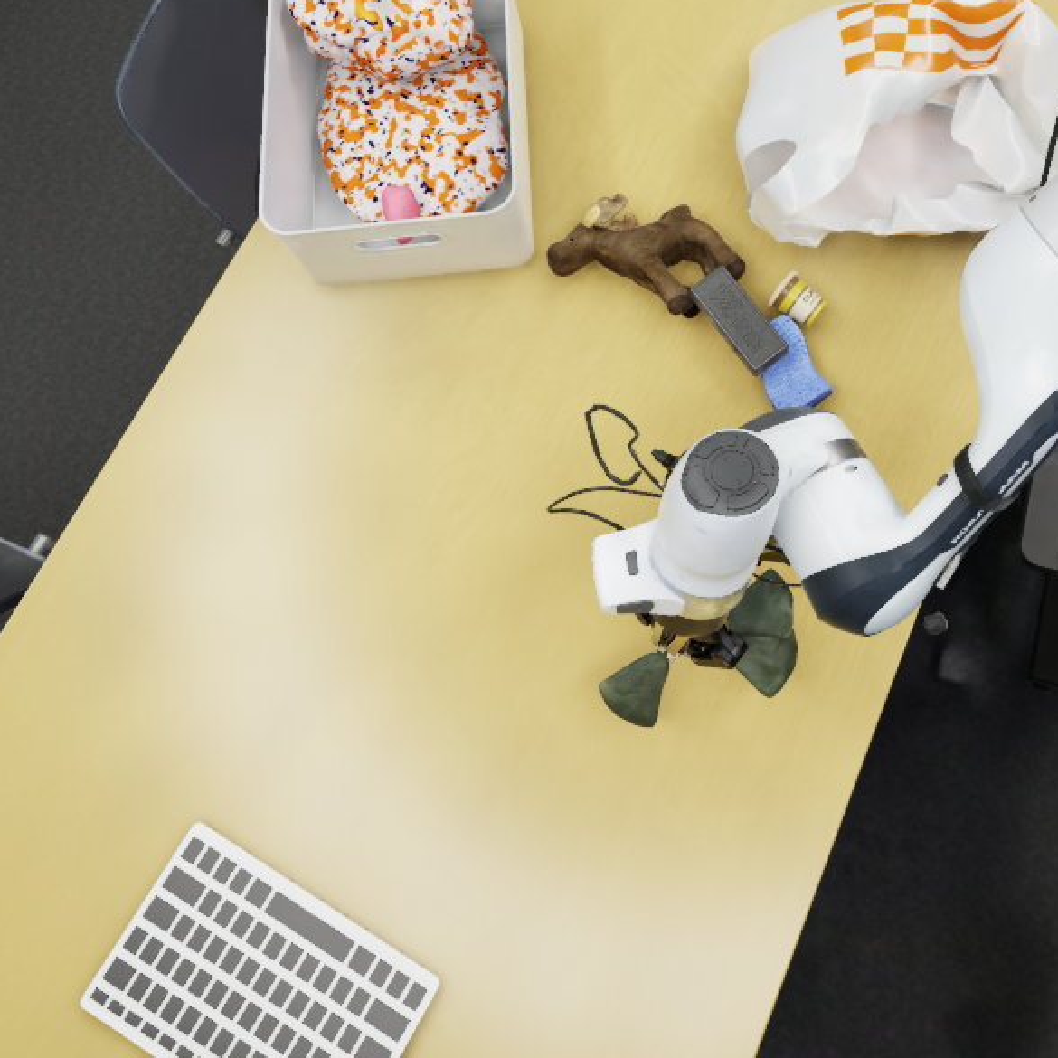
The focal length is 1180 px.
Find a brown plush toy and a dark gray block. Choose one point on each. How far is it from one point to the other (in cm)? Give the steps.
Brown plush toy: pixel (702, 245), depth ≈ 139.0 cm
Dark gray block: pixel (724, 299), depth ≈ 135.1 cm
Offset in the image plane ≈ 7.0 cm
Depth offset = 139.0 - 135.1 = 3.9 cm
Total distance = sqrt(offset in the image plane^2 + depth offset^2) = sqrt(7.0^2 + 3.9^2) = 8.0 cm
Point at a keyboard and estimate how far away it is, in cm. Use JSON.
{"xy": [221, 973], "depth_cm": 116.8}
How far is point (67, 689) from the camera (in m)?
1.29
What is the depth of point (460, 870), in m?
1.20
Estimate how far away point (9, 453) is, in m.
2.49
